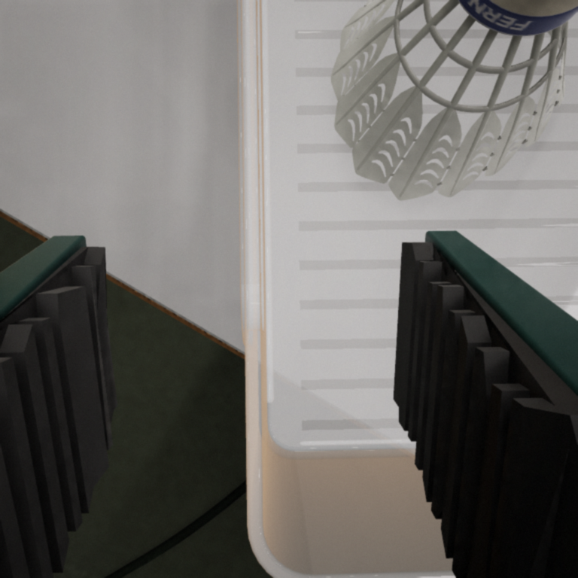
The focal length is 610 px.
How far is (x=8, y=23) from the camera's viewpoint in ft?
0.55

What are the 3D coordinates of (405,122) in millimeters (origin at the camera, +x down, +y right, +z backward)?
(-38, 26, -139)

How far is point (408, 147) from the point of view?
0.474ft

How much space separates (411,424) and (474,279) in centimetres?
2.2

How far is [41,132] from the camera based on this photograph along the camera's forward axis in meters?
0.17

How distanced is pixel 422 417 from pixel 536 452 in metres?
0.03

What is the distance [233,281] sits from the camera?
0.539 feet

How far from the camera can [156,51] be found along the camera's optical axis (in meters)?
0.17

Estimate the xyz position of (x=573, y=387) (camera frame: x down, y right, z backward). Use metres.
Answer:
(0.007, 0.019, -0.041)

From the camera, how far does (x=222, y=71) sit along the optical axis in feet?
0.55

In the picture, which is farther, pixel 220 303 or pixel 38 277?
pixel 220 303

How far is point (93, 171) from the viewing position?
165 mm

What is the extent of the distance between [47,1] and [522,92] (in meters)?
0.13

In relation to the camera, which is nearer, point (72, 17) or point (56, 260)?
point (56, 260)

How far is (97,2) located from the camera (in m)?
0.17

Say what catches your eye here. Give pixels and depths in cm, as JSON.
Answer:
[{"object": "white shuttlecock", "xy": [509, 22], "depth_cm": 10.4}]

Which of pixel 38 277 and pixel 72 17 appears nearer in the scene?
pixel 38 277
